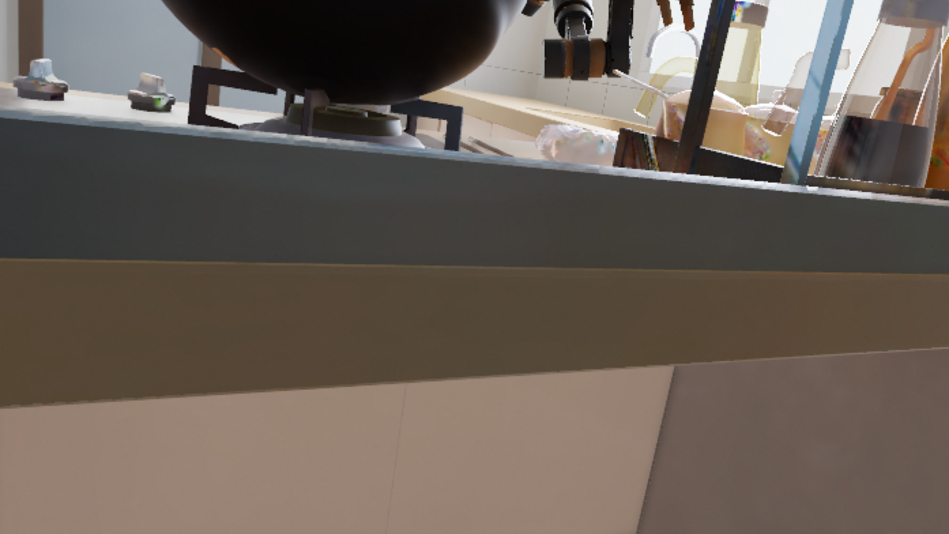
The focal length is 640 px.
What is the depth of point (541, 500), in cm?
112.4
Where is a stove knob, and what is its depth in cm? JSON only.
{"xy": [45, 81], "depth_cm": 58.0}
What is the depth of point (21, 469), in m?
0.770
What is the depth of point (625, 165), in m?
0.628
